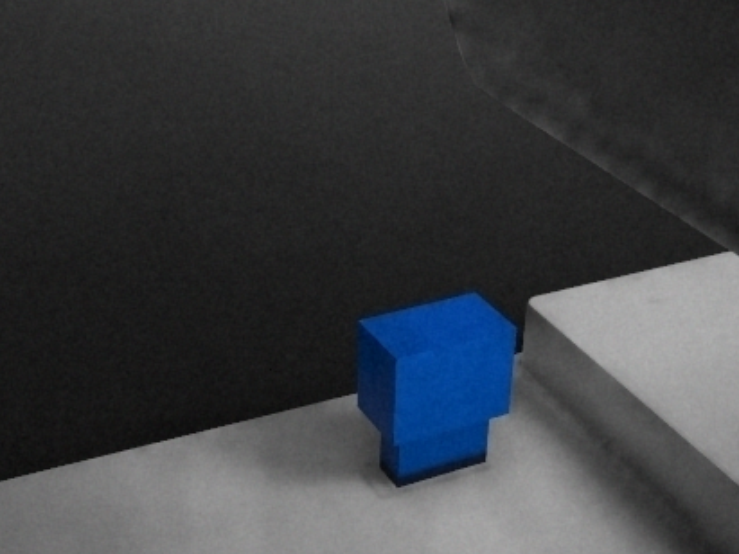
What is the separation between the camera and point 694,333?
0.225m

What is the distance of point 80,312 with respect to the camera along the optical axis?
0.267 metres

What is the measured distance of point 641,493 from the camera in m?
0.208

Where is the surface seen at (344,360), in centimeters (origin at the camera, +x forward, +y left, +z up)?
(25.3, 0.5, -1.6)

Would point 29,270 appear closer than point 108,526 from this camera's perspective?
No

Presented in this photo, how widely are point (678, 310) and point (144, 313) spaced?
0.106 meters

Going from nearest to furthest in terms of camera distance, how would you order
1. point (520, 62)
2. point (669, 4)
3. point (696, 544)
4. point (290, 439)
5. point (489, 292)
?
point (669, 4) → point (520, 62) → point (696, 544) → point (290, 439) → point (489, 292)

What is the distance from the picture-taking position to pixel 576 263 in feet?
0.949

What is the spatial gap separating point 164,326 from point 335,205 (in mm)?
66

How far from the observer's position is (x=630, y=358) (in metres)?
0.218

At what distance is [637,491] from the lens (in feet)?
0.685

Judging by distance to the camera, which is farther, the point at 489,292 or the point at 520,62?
the point at 489,292

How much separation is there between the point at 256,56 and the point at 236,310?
6.09 inches

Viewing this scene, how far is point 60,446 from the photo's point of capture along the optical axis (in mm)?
226

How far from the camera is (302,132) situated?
352 millimetres

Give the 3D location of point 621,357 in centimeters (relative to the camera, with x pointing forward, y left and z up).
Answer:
(21.8, -4.1, -1.3)

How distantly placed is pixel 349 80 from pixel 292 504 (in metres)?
0.206

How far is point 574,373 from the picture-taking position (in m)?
0.223

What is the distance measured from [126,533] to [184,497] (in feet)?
0.039

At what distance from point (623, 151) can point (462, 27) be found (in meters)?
0.030

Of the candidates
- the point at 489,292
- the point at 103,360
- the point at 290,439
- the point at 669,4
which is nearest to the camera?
the point at 669,4

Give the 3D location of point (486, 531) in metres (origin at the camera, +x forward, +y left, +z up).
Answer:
(0.199, -0.018, -0.039)
